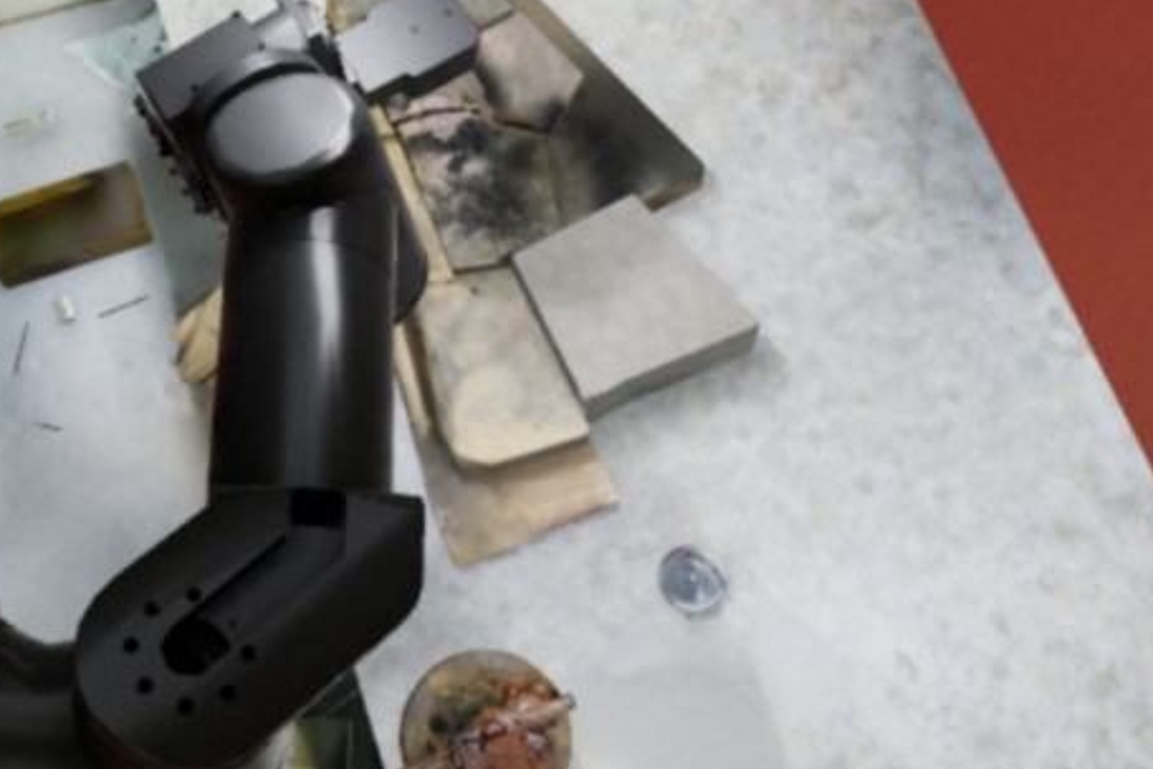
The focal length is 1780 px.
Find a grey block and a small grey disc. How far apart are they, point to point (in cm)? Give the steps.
Grey block: at (620, 327), depth ≈ 104.7 cm
Small grey disc: at (704, 583), depth ≈ 103.4 cm
Difference across the image ≈ 15.4 cm
Depth difference = 104.7 − 103.4 = 1.3 cm
Straight-line distance = √(difference across the image² + depth difference²) = √(15.4² + 1.3²) = 15.5 cm
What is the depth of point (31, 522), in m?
1.312
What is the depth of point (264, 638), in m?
0.599
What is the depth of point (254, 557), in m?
0.616
